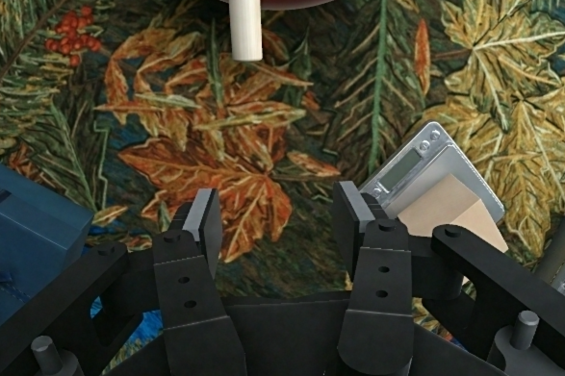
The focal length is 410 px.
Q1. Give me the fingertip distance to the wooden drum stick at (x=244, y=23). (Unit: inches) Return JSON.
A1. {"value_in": 3.8}

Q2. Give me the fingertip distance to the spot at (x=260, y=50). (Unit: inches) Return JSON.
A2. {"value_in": 3.5}

